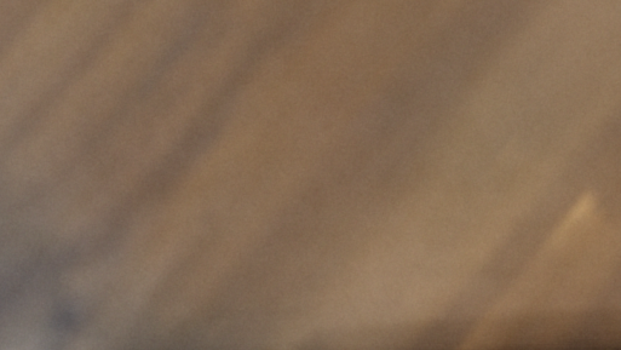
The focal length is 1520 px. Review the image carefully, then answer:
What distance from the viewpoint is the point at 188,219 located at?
0.435ft

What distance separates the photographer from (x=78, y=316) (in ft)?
0.435

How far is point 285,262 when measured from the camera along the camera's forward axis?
0.132 m

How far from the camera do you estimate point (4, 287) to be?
13.3cm

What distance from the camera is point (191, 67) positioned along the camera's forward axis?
0.439 feet

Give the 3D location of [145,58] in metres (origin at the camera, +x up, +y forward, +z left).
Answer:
(0.010, 0.134, 0.014)

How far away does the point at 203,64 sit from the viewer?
0.438ft

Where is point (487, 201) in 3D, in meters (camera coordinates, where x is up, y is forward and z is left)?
(-0.002, 0.131, -0.015)

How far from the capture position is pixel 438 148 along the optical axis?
0.132m

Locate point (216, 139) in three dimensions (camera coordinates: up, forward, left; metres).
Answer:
(0.003, 0.133, 0.008)

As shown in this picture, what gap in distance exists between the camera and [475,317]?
0.429 ft

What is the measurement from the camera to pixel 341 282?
0.431 feet
